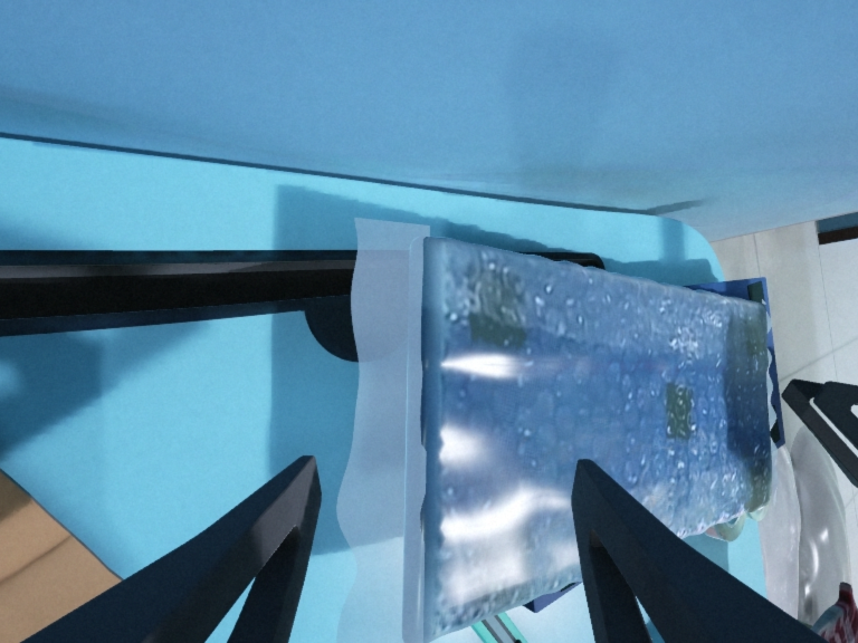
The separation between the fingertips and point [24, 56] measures 0.127 m.
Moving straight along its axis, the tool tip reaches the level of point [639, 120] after 0.098 m.
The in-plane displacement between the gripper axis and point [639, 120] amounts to 0.066 m right and 0.072 m up.
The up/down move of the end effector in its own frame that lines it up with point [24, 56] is 0.087 m up.
